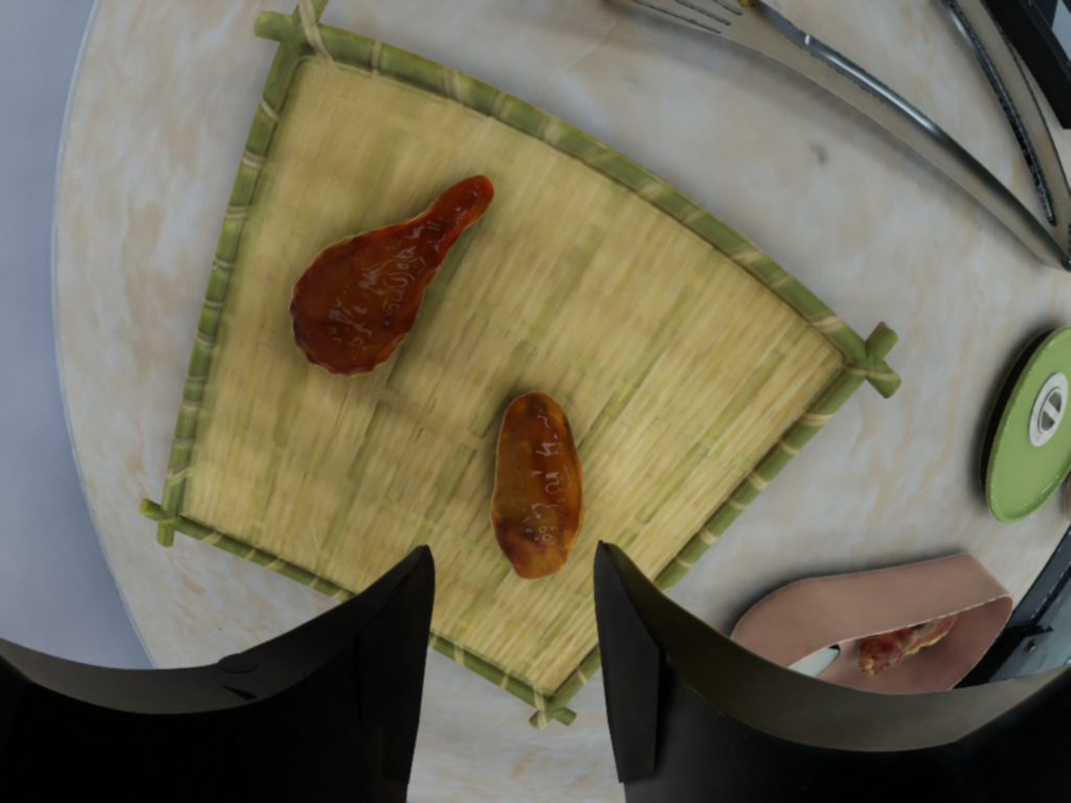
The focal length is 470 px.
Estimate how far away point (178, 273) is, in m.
0.148
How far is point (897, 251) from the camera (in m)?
0.133
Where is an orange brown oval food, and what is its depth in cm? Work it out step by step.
Position in the image: (524, 469)
Edge pixels: (494, 485), (582, 485)
Size in the image = 582 - 494 = 88 px
Real size: about 2.9 cm
Distance = focal length * real size / size in the image = 470 * 2.9 / 88 = 15.5 cm
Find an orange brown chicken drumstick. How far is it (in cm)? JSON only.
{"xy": [366, 295], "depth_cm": 12.1}
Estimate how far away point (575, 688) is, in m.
0.183
